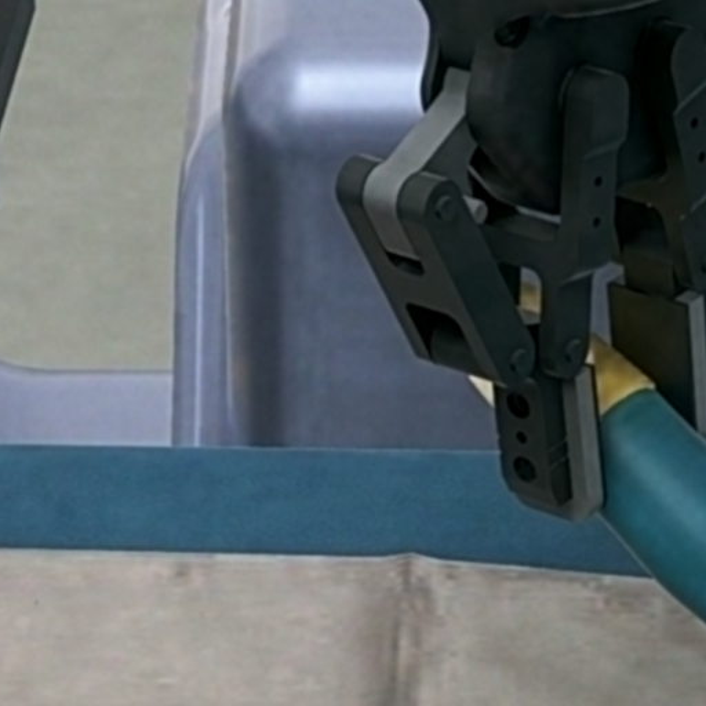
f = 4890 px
As far as I can tell, pixel (x=357, y=69) is 1.5 m from the camera.
The camera depth at pixel (x=550, y=131) is 1.0 m.
The extra depth of pixel (x=195, y=155) over pixel (x=425, y=93) is 0.6 m.
Measured from the camera, the farther of pixel (x=19, y=523) and pixel (x=592, y=193) is pixel (x=19, y=523).
The range from the camera to pixel (x=236, y=272) is 1.5 m.
